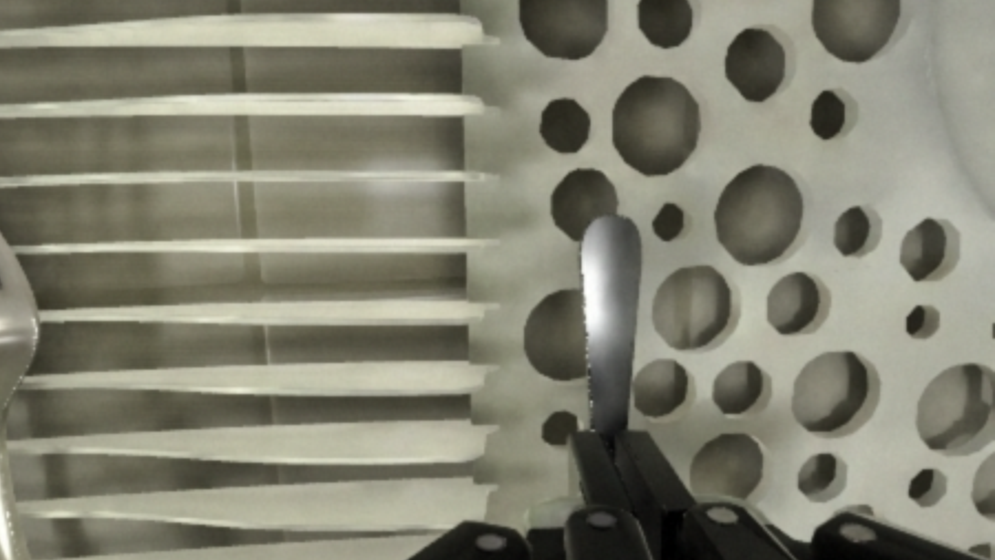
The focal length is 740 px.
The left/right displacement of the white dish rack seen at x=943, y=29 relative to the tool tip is 3 inches to the right.
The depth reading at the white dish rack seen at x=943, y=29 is 7 inches.
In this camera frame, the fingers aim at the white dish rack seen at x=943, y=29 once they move up.
